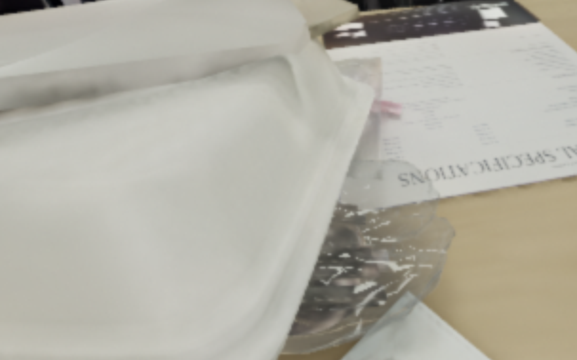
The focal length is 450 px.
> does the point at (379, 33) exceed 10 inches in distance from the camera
Yes
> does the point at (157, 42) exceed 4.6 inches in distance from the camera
Yes
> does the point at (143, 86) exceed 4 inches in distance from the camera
Yes
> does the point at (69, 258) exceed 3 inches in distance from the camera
Yes
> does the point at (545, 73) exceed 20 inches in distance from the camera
No
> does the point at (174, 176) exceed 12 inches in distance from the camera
No
